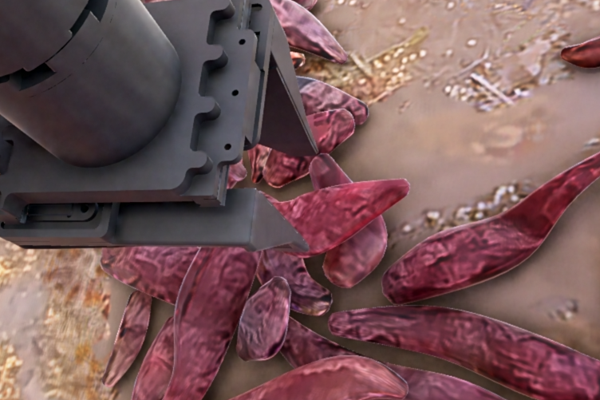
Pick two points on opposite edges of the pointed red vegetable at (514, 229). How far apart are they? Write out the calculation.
Physical size ~ 2.4 cm
Endpoints: (505, 210), (528, 257)
Size in pixels = sqrt((528 - 505)**2 + (257 - 210)**2) = 52 px
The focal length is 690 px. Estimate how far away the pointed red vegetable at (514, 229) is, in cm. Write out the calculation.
Distance from the camera = focal length * physical size / size in pixels = 690 * 2.4 / 52 = 31.8 cm
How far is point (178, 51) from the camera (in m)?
0.238
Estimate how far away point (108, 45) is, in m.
0.193
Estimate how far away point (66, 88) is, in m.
0.192
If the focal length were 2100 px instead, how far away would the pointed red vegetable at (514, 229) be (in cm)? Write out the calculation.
Distance from the camera = focal length * physical size / size in pixels = 2100 * 2.4 / 52 = 96.9 cm
